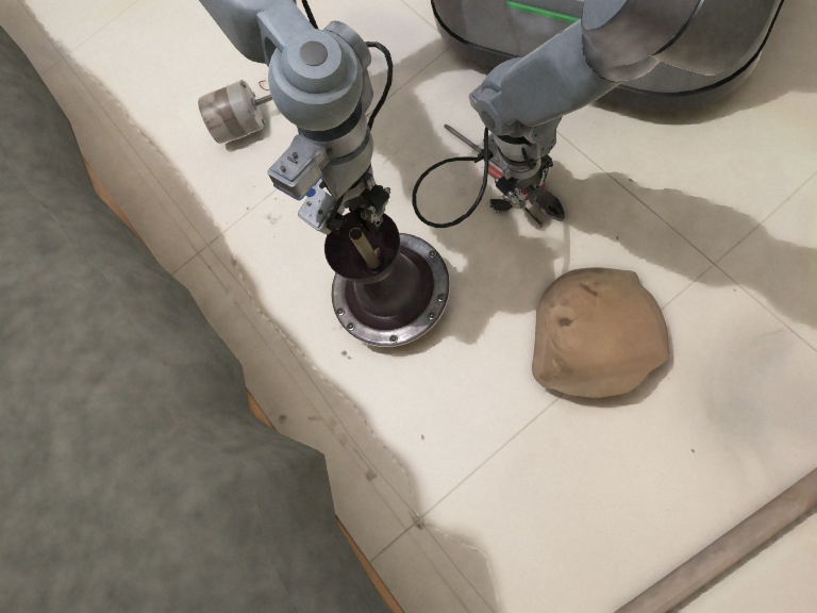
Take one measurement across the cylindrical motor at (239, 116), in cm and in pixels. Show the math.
Actual size ≈ 9.6 cm
Edges: (227, 84), (247, 134)
Apparent size = sqrt((247 - 227)^2 + (134 - 84)^2) = 54 px
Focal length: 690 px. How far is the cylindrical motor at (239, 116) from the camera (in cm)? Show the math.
Distance = focal length * actual size / apparent size = 690 * 9.6 / 54 = 122.7 cm
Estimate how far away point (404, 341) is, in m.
1.09
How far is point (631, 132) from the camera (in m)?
1.19
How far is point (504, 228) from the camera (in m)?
1.18
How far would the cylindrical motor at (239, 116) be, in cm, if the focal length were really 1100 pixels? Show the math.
Distance = focal length * actual size / apparent size = 1100 * 9.6 / 54 = 195.6 cm
